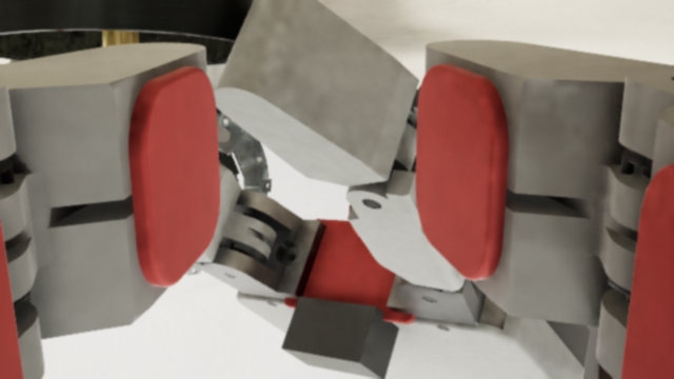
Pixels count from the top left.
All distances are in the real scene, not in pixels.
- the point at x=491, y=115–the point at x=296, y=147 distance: 4.3 in.
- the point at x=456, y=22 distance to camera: 12.4 in.
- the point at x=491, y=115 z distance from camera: 4.1 in.
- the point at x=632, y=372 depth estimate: 2.9 in.
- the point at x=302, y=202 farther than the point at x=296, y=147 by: 56.7 in.
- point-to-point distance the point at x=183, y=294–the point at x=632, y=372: 48.9 in.
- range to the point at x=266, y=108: 7.7 in.
